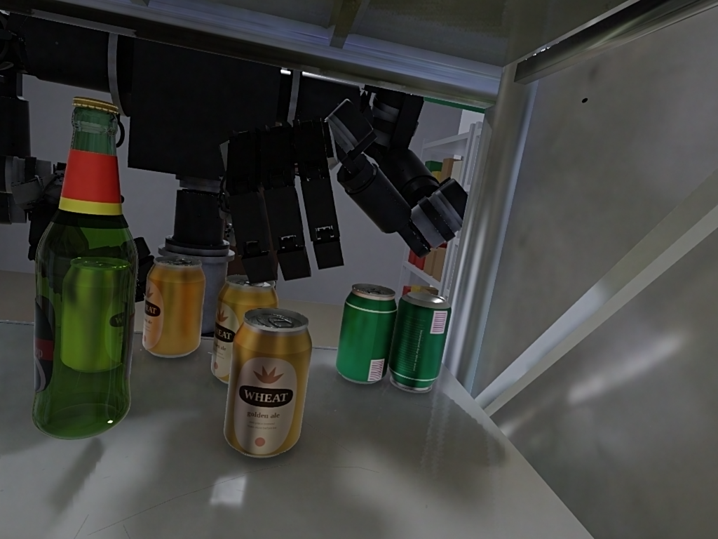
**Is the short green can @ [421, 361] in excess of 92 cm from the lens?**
no

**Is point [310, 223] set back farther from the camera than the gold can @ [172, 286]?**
no

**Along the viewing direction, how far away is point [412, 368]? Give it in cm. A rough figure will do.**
51 cm

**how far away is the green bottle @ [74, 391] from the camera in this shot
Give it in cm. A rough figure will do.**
33 cm

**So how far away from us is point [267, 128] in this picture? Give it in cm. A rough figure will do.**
43 cm

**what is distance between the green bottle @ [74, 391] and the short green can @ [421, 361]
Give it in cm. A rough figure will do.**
34 cm

